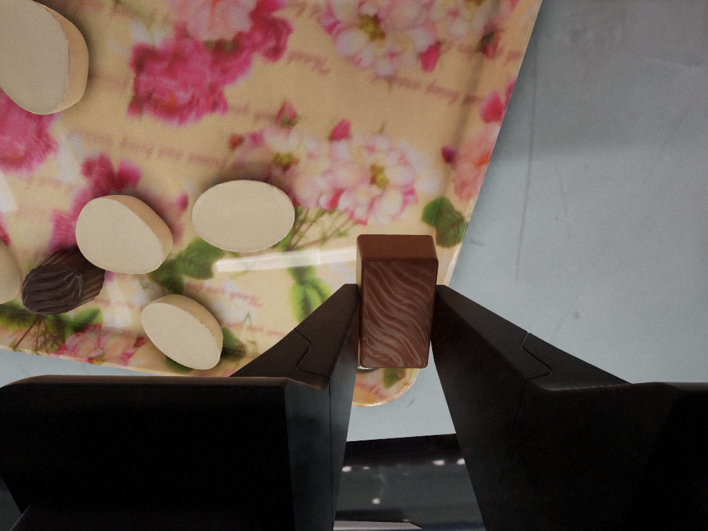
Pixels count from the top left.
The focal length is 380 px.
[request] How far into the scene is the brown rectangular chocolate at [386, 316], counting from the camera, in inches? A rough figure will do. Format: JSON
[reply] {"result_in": 4}
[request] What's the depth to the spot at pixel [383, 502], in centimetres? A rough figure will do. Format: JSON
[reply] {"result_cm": 24}
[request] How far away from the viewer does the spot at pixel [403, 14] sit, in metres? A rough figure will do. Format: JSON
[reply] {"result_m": 0.13}
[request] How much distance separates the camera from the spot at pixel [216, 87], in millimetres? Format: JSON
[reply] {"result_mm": 142}
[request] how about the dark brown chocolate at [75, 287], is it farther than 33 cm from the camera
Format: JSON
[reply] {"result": false}
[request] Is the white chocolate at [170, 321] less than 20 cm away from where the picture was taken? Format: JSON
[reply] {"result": true}
